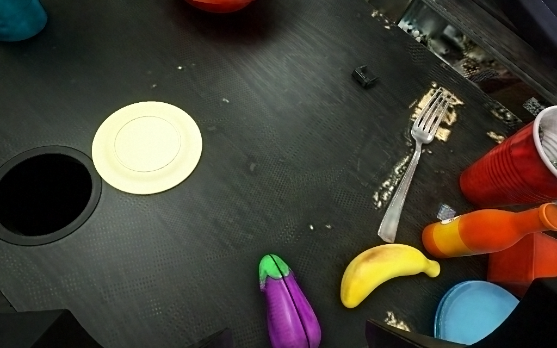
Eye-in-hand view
How far away does the black clip at pixel x=361, y=77 sit from the point where this was shot?
Options: 0.326 m | 0.219 m | 0.486 m
0.326 m
Looking at this photo, what's the depth of the yellow banana toy at pixel x=388, y=262?
Options: 0.231 m | 0.457 m
0.231 m
Tell me if the spot at x=293, y=65 is beyond 0.55 m from the camera.
Options: No | Yes
No
